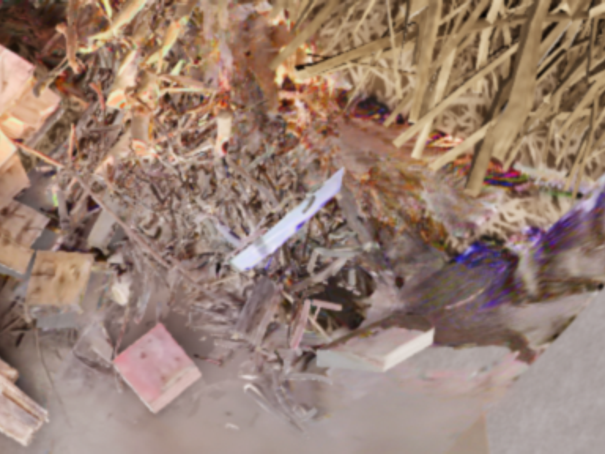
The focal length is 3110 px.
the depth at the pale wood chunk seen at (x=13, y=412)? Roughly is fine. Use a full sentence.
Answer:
From the viewpoint of this photo, the pale wood chunk seen at (x=13, y=412) is 4.4 metres away.
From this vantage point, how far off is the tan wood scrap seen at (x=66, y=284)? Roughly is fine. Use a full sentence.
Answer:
In camera coordinates, the tan wood scrap seen at (x=66, y=284) has a depth of 4.4 metres.
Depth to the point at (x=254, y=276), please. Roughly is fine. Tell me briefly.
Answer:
The point at (x=254, y=276) is at a depth of 4.4 metres.
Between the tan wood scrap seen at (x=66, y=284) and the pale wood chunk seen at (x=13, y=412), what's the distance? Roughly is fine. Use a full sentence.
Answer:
The actual distance between the tan wood scrap seen at (x=66, y=284) and the pale wood chunk seen at (x=13, y=412) is close to 0.2 metres.
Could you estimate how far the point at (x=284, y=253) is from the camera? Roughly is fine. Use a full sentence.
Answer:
The point at (x=284, y=253) lies at roughly 4.4 metres from the camera.
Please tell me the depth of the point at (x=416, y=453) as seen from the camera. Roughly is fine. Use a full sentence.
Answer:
Seen from the camera, the point at (x=416, y=453) lies at a depth of 4.4 metres.
